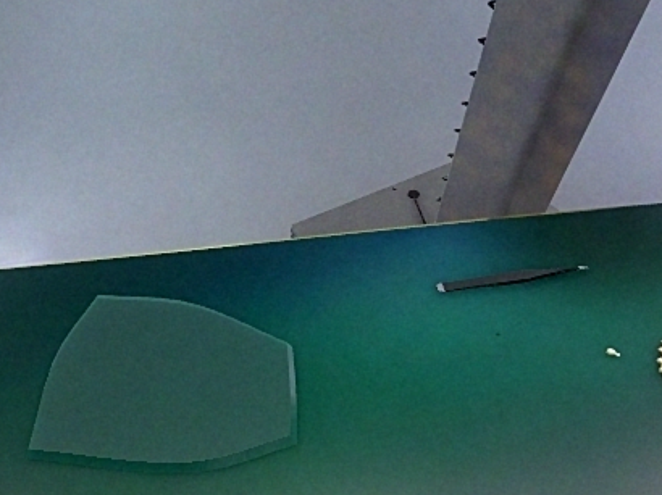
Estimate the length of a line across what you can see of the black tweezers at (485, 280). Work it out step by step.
True span ≈ 12.3 cm
Opposite edges: (436, 288), (576, 268)
Span in the image = √((576 - 436)² + (288 - 268)²) = 141 px
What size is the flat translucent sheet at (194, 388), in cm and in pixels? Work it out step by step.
True span ≈ 17.8 cm
Opposite edges: (48, 375), (295, 398)
Span in the image = √((295 - 48)² + (398 - 375)²) = 248 px
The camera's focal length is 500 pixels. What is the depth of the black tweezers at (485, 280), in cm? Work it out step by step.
Depth = focal length × true span / span in the image = 500 × 12.3 / 141 = 43.6 cm
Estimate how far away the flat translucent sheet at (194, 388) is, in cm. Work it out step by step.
Depth = focal length × true span / span in the image = 500 × 17.8 / 248 = 35.9 cm
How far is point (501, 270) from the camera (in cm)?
43.1
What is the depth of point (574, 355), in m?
0.38
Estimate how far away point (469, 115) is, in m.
0.80
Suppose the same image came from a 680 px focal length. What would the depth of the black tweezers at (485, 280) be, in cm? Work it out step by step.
Depth = focal length × true span / span in the image = 680 × 12.3 / 141 = 59.3 cm
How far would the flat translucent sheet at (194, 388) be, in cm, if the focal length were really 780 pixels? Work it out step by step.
Depth = focal length × true span / span in the image = 780 × 17.8 / 248 = 56.0 cm
